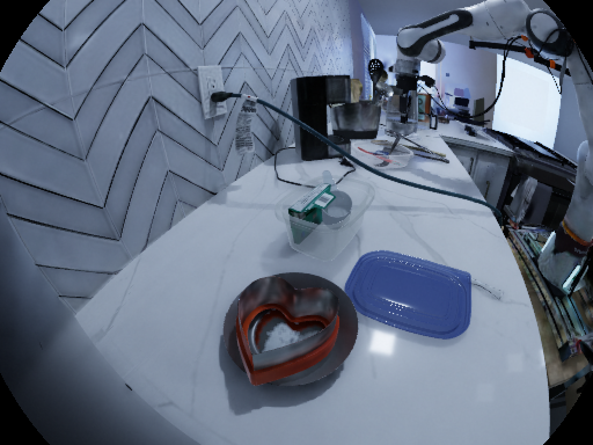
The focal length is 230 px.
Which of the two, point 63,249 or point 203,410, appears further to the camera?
point 63,249

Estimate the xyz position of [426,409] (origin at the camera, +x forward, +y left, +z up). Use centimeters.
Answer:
(13.2, -11.6, -16.7)

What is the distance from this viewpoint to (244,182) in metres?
0.57

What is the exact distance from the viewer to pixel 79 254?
0.774 ft

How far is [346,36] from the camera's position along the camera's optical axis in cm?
138.1

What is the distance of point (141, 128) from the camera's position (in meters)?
0.31

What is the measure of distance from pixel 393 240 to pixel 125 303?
16.50 inches

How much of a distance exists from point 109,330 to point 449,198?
668mm

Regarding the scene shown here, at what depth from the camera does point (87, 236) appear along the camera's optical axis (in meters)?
0.25

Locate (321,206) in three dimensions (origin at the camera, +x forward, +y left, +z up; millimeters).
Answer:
(318, -35, 22)

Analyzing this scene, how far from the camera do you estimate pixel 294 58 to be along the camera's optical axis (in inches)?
29.05

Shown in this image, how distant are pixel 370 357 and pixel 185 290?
24.4cm

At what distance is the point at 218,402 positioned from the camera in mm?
158

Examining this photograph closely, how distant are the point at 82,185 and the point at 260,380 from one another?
0.35 meters

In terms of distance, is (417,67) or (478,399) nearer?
(478,399)

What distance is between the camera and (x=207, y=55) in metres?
0.39

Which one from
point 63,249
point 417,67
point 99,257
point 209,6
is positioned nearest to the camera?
point 63,249
